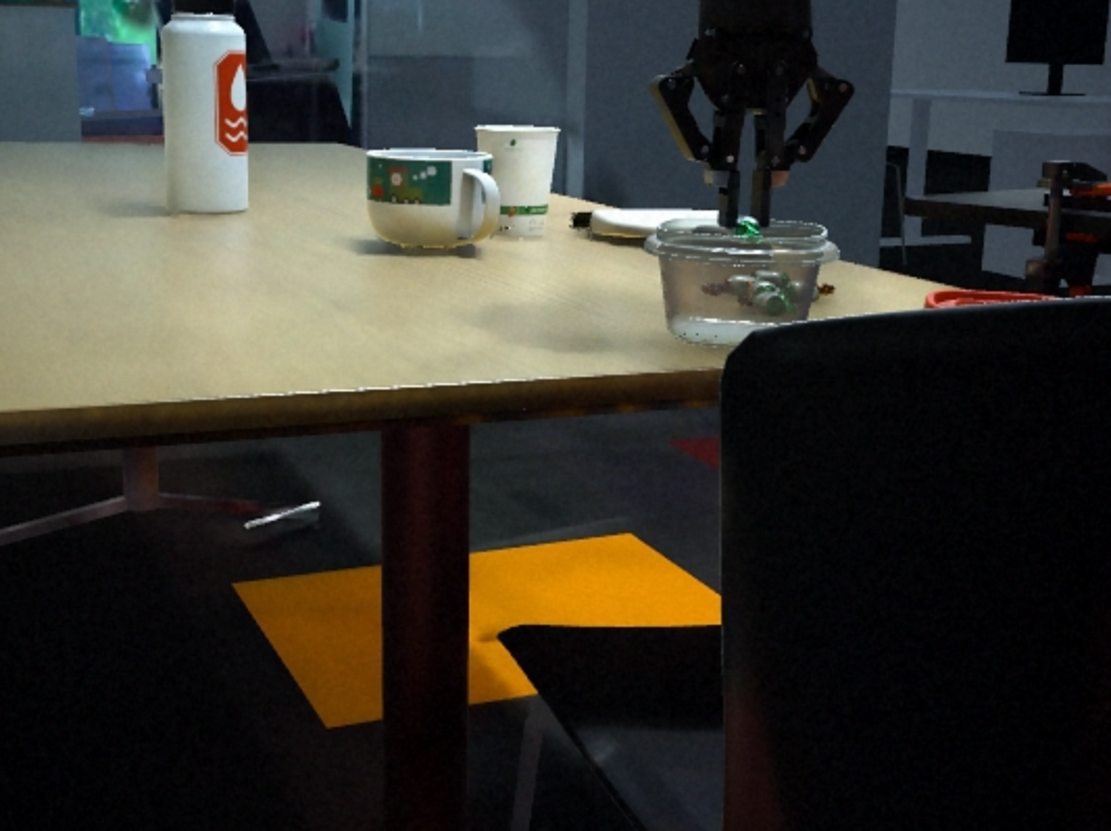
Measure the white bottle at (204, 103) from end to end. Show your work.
Real span: about 21.5 cm
Edge pixels: (202, 12), (207, 214)
Apparent span = sqrt((207 - 202)^2 + (214 - 12)^2) = 202 px
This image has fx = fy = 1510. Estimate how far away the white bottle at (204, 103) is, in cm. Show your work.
Distance = focal length * real span / apparent span = 1510 * 21.5 / 202 = 160.7 cm
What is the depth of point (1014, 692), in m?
0.758
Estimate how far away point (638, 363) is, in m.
0.930
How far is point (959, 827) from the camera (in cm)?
77.5
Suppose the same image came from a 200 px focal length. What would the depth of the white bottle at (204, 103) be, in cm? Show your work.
Distance = focal length * real span / apparent span = 200 * 21.5 / 202 = 21.3 cm
